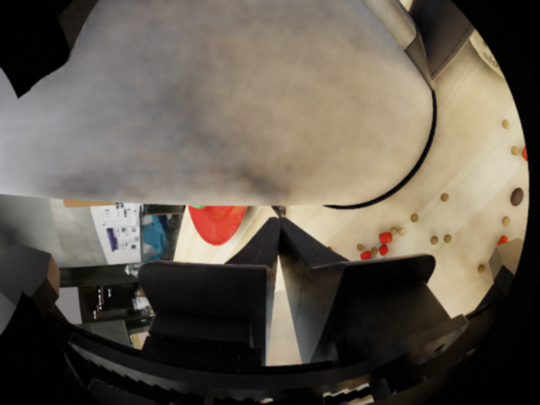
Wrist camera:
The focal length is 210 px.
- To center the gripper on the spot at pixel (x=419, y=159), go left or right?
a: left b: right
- b
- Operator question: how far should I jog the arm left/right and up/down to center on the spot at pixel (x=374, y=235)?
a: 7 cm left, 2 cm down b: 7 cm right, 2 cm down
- b
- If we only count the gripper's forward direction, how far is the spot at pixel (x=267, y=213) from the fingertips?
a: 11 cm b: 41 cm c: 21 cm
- a
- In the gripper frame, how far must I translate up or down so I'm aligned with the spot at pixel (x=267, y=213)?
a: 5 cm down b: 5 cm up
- a
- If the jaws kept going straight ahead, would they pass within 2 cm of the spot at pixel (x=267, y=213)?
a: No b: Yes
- a
